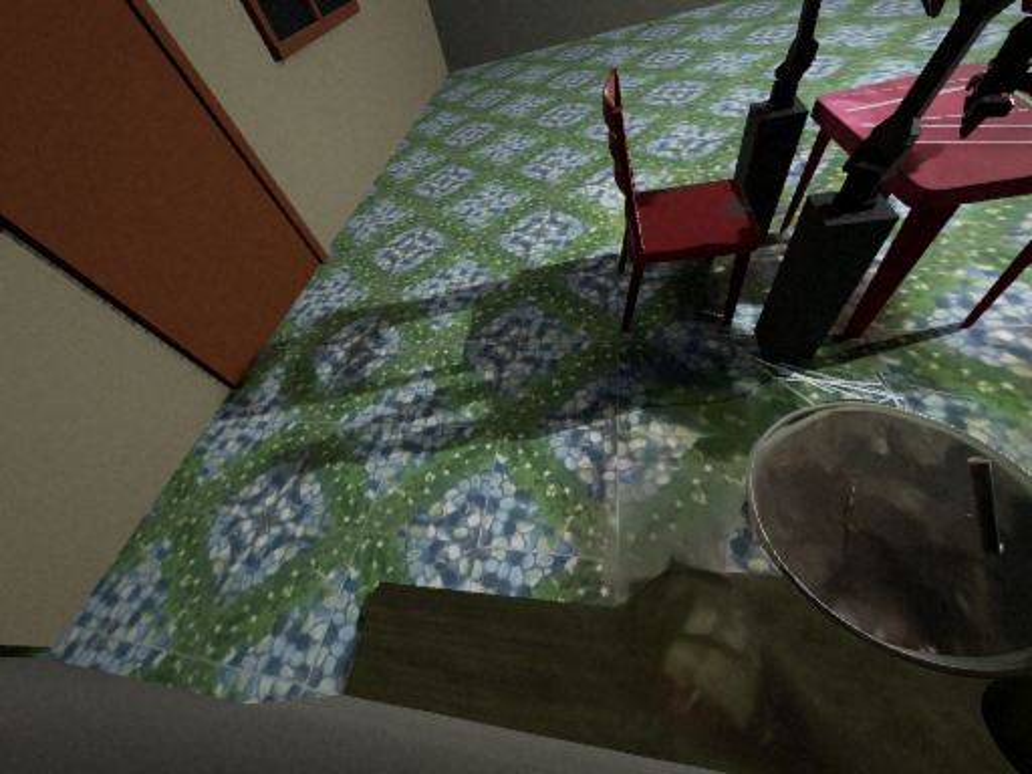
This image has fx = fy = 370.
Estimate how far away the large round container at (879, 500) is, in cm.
83.6
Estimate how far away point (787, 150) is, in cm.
129.0
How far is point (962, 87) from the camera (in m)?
1.075
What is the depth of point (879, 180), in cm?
80.5
